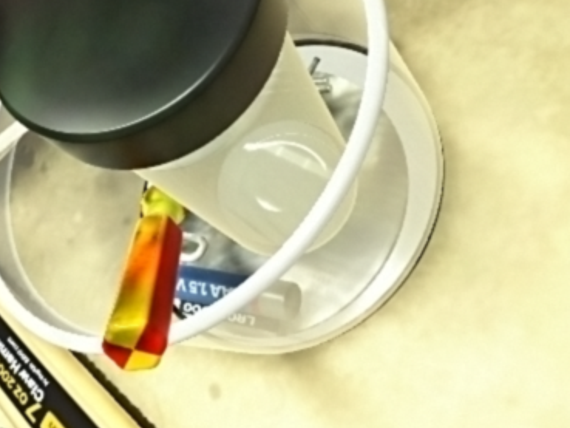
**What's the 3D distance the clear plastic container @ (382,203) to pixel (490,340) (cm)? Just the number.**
4.6

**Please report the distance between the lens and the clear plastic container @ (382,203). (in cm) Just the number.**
14.6

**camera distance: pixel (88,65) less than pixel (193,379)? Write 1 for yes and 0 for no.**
1

